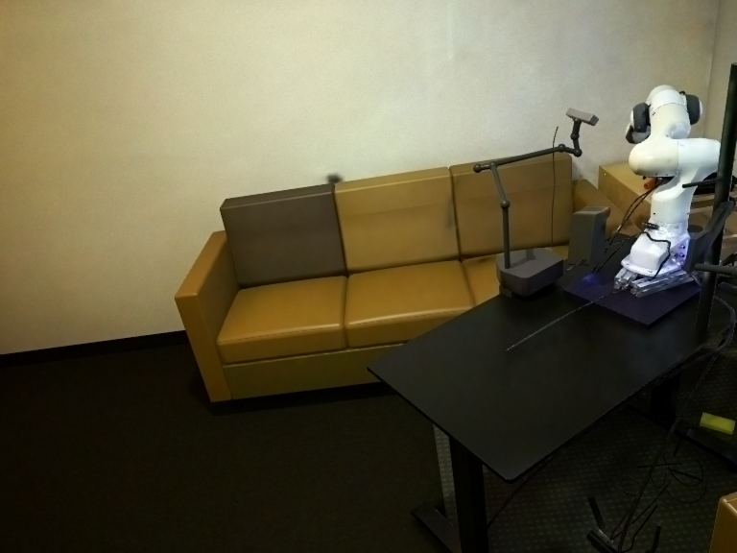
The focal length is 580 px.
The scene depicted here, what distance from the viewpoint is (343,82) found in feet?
9.073

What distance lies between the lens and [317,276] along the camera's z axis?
3.003 metres

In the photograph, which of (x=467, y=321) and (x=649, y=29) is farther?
(x=649, y=29)

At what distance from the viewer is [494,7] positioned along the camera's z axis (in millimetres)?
2621

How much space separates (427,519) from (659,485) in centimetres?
85.8

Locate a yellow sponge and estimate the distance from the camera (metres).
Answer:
[719, 426], 2.281 metres

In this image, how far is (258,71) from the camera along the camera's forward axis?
2740 mm

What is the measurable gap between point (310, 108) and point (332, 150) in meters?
0.227

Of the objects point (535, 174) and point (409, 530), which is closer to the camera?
point (409, 530)

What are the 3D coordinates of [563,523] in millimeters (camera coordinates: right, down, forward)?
(681, 862, 2035)

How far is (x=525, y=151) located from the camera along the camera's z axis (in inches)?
115.26

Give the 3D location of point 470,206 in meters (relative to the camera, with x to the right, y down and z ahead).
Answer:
(0.506, -0.344, 2.885)

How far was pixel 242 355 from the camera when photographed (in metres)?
2.624

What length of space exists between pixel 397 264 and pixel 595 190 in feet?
3.337

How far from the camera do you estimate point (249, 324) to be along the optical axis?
8.681 ft

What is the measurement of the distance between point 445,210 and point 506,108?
56.7 centimetres

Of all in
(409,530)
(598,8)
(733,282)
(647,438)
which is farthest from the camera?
(598,8)

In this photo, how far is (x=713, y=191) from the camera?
247.1 cm
